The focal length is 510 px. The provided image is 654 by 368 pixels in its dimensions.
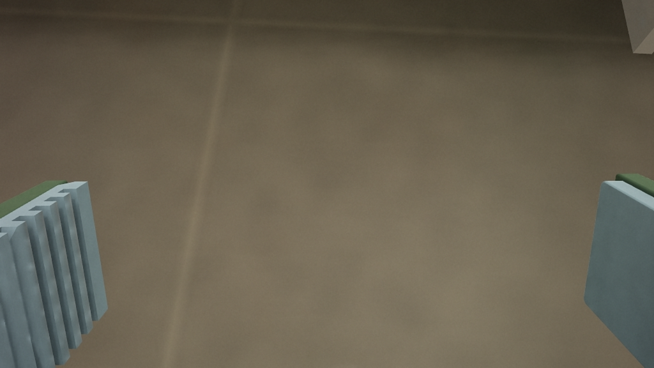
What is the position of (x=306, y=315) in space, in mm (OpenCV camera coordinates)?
(-20, 126, 488)

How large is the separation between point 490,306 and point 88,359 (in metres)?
0.38

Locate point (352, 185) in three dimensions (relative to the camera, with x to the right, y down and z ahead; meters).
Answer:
(0.028, 0.002, 0.543)

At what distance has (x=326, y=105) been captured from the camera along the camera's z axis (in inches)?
23.05

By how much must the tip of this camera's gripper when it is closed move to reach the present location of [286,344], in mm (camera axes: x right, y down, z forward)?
(-40, 139, 389)

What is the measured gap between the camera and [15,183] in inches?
21.64

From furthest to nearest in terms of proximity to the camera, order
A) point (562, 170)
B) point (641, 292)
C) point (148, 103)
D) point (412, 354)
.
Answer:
point (148, 103) > point (562, 170) > point (412, 354) > point (641, 292)

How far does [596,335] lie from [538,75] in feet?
0.97

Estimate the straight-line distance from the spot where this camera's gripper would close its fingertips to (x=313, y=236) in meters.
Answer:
0.43

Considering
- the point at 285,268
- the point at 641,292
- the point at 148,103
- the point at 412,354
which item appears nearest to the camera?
the point at 641,292

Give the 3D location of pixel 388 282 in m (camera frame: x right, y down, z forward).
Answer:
(0.060, 0.097, 0.500)

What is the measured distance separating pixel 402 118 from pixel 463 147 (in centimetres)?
7.5

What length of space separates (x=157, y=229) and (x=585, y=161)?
46.1 centimetres

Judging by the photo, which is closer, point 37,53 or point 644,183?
point 644,183

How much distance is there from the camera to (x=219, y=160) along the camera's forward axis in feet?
1.83

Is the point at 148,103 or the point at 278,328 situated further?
the point at 148,103

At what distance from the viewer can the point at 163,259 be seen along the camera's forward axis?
513 millimetres

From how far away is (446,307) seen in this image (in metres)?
0.49

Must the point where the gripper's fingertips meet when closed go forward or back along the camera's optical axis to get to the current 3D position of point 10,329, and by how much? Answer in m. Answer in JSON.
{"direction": "back", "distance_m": 0.023}

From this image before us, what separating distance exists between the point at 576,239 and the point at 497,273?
92 mm

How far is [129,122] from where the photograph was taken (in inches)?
22.81

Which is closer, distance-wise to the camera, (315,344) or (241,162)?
(315,344)

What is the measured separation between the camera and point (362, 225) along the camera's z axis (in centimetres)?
52.5

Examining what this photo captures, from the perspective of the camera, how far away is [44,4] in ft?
2.14

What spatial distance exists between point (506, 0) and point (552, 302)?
38.0cm

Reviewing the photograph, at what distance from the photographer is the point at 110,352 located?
476 mm

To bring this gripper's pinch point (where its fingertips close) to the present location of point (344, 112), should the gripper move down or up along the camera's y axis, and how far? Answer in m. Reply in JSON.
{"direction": "up", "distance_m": 0.093}
